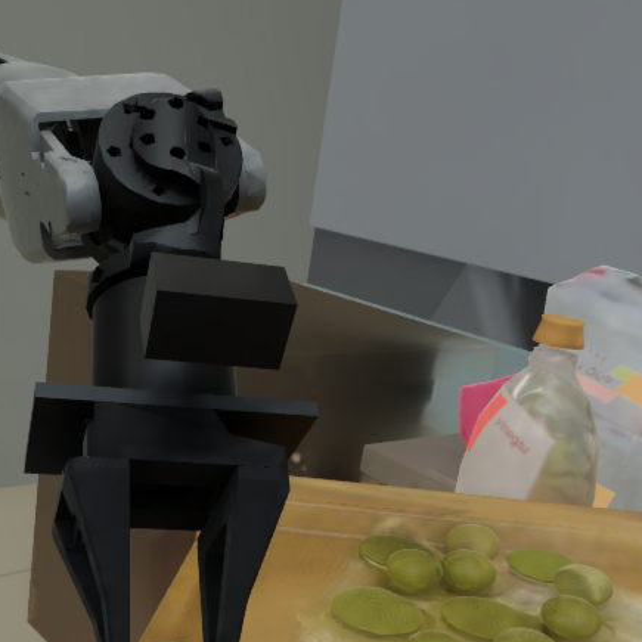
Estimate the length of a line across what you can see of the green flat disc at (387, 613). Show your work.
Real span: about 5.3 cm
Endpoints: (330, 602), (423, 620)
Span in pixels = sqrt((423 - 330)^2 + (620 - 602)^2) = 95 px
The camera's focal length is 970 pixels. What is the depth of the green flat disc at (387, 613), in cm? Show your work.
Distance = focal length * real span / span in pixels = 970 * 5.3 / 95 = 54.1 cm
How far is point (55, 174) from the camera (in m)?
0.41
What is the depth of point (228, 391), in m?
0.37
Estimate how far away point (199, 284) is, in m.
0.28
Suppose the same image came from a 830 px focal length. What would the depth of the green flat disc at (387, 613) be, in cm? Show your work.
Distance = focal length * real span / span in pixels = 830 * 5.3 / 95 = 46.3 cm
